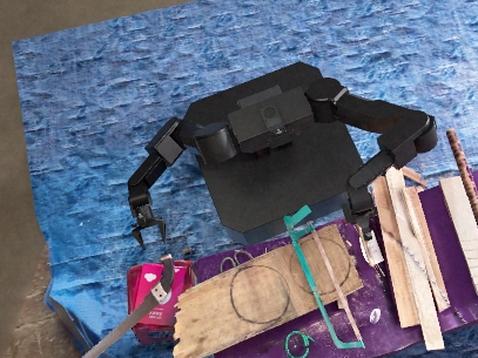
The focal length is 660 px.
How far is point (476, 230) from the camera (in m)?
2.162
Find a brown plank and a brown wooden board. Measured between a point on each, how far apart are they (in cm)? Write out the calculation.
Brown plank: pixel (429, 250), depth: about 217.0 cm
Brown wooden board: pixel (268, 294), depth: about 209.7 cm
Difference in the image plane: about 54.0 cm
Depth difference = 217.0 - 209.7 = 7.3 cm
Distance = sqrt(difference in the image plane^2 + depth difference^2) = sqrt(54.0^2 + 7.3^2) = 54.5 cm
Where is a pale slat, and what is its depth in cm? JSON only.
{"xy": [476, 248], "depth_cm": 214.5}
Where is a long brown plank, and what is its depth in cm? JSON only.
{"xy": [403, 303], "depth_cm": 212.7}
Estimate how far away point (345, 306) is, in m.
2.074
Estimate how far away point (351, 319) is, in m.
2.058
